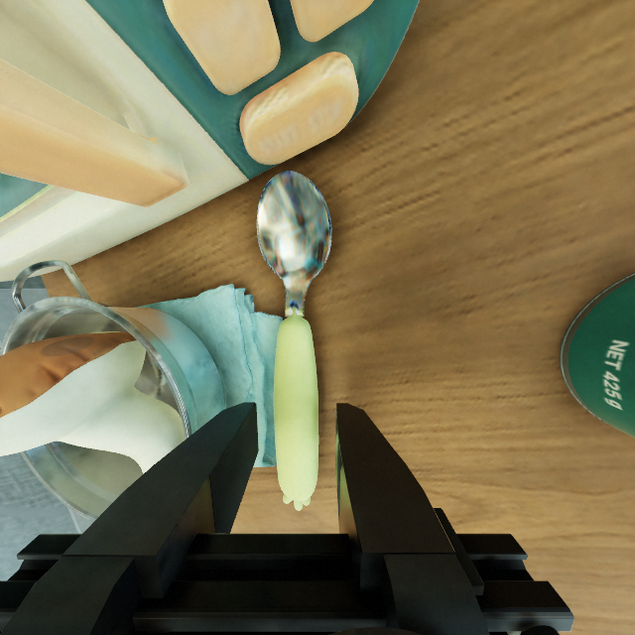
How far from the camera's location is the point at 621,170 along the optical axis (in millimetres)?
61

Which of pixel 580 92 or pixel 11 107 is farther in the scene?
pixel 580 92

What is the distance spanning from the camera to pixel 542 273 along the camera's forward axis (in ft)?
0.228

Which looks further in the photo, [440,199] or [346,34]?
[440,199]

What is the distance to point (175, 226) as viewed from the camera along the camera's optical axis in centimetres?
9.4

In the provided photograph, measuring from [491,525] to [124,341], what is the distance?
193 mm

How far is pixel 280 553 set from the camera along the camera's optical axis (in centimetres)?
3.6

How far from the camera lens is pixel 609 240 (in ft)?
0.211

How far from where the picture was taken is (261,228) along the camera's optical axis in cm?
7.3

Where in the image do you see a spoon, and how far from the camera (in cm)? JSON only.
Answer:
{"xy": [300, 243], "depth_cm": 7.5}

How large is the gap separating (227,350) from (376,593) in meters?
0.087

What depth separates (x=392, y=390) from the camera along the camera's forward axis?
0.087 m

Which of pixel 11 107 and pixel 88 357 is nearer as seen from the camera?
pixel 11 107

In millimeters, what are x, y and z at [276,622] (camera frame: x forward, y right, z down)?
(29, -7, 49)

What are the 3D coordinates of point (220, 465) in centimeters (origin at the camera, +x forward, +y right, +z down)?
(4.8, -2.5, 3.9)

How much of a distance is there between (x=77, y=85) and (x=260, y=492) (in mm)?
177

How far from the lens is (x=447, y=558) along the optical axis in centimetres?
3.0

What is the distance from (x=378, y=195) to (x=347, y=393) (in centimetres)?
8.9
